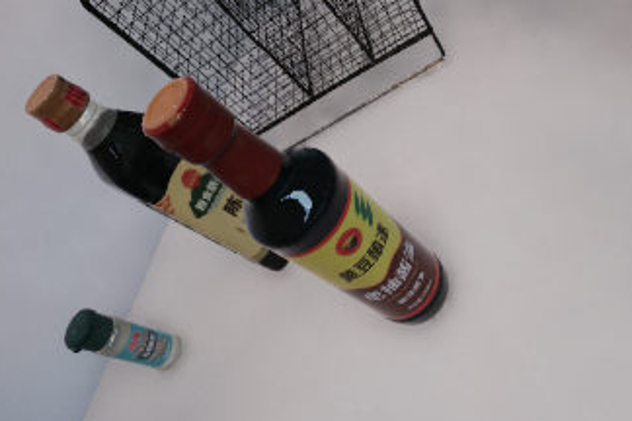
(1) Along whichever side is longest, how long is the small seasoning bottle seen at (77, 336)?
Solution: 4.1 inches.
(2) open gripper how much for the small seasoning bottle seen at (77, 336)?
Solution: About 1.4 inches across.
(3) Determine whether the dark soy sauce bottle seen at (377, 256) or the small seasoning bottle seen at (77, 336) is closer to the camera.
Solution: Closer: the dark soy sauce bottle
